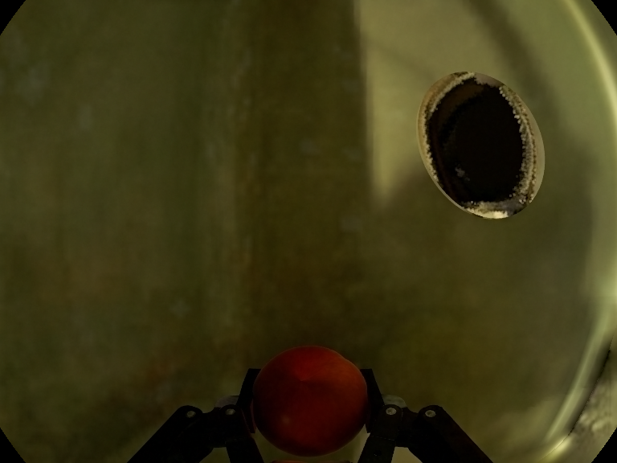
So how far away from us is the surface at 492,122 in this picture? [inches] ~5.3 inches
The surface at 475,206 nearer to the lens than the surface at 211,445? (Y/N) N
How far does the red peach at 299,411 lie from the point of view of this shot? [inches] ~3.7 inches
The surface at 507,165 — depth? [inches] ~5.3 inches
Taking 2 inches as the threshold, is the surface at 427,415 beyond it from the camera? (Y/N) Y
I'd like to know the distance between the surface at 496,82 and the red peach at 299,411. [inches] ~9.6 inches
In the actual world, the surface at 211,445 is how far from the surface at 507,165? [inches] ~9.6 inches
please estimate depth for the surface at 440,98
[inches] ~5.5 inches
